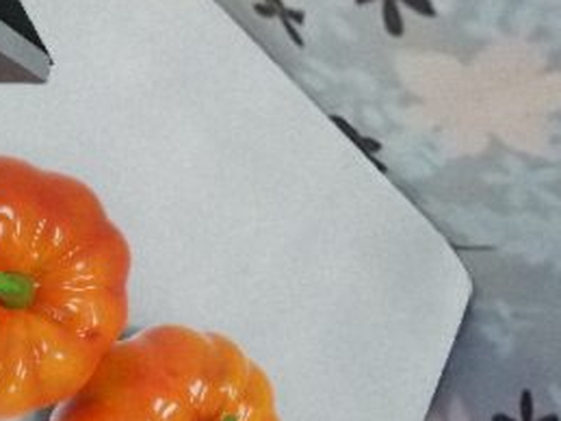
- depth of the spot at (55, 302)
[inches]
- 8.1in
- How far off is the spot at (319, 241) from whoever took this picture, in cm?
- 34.5cm
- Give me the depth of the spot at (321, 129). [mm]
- 352mm
